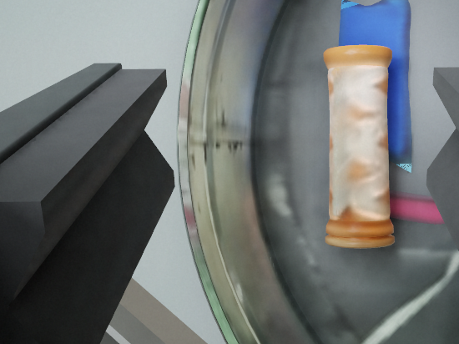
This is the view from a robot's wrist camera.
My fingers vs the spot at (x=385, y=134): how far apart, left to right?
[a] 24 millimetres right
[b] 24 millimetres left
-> a
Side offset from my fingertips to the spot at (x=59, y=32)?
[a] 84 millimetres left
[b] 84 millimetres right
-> a
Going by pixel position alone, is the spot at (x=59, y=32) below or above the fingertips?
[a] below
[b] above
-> b
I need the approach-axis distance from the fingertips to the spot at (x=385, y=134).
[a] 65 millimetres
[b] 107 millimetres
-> a
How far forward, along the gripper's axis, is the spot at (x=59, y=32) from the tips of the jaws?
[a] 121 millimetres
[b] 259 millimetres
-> a
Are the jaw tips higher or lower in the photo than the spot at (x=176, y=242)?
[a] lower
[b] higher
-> b
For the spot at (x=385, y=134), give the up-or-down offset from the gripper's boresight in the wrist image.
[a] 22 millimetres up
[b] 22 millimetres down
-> b
